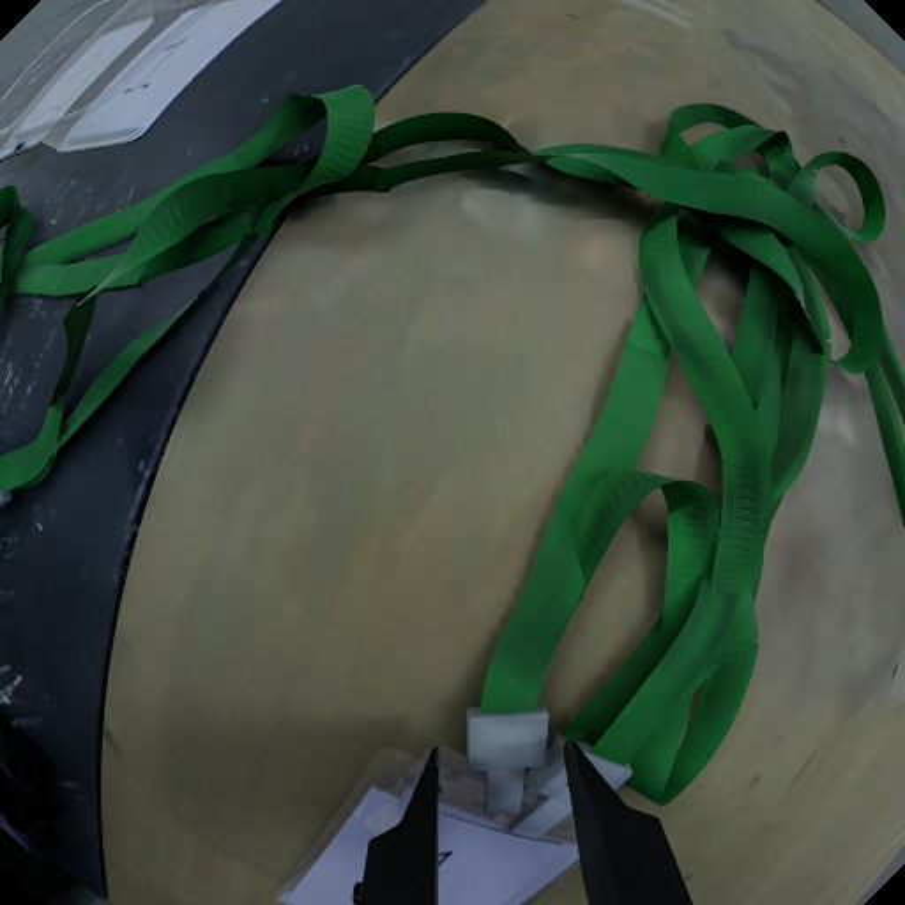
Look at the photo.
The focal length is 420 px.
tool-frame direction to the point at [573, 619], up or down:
up
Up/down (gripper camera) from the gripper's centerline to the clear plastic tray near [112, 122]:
up
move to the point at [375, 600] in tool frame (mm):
left by 33, then up by 32, then forward by 23
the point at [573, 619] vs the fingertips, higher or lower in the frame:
higher
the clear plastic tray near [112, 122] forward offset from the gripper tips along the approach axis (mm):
55
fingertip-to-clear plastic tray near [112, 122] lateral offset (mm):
left by 169
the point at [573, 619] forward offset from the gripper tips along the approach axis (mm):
22
